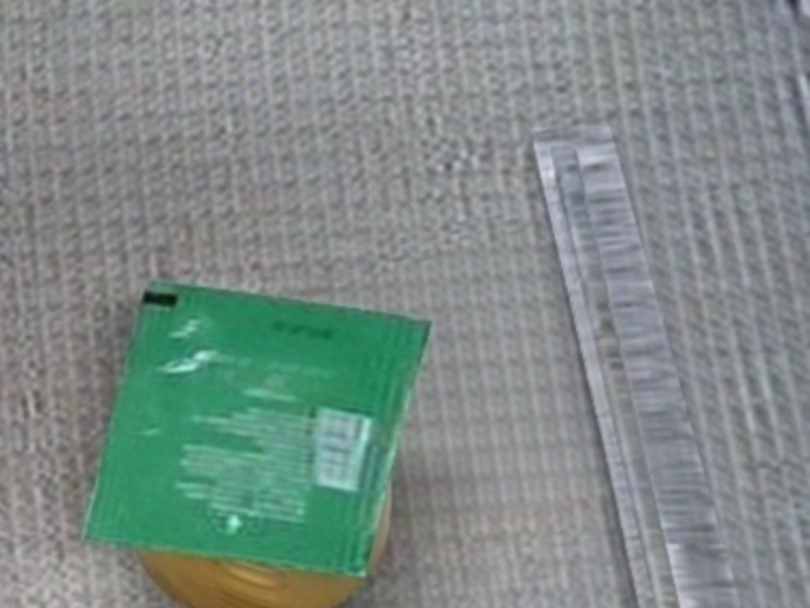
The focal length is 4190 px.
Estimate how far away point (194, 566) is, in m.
1.353
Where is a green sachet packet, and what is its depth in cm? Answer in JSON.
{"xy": [222, 387], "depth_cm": 135.3}
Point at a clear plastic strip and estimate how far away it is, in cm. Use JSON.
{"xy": [692, 555], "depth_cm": 137.2}
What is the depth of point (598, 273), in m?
1.426
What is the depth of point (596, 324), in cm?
141.5
